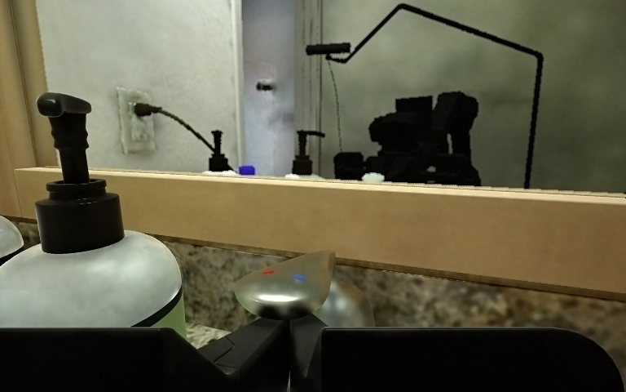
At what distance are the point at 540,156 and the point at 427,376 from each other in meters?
0.209

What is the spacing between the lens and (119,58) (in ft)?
0.864

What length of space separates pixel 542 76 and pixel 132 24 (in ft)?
1.045

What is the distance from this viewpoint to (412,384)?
27 millimetres

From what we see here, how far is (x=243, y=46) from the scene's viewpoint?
227 mm

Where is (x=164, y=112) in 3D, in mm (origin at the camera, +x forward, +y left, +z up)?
(259, 134, 75)

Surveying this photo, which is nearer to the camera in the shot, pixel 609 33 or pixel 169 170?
pixel 609 33

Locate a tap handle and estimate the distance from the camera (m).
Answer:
(266, 291), 0.074 m

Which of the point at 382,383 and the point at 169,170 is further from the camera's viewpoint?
the point at 169,170

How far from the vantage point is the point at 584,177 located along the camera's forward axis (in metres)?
0.177

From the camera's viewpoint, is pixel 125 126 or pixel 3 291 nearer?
pixel 3 291

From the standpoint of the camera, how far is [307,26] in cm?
21.0

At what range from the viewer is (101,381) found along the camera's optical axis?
1.07 inches

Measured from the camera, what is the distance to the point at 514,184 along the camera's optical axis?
189mm

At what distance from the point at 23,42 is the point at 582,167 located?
498mm

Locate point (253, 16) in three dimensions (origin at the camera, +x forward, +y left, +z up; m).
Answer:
(0.221, 0.045, 0.137)

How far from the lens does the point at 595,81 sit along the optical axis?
168 millimetres

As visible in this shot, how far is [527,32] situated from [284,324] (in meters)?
0.214
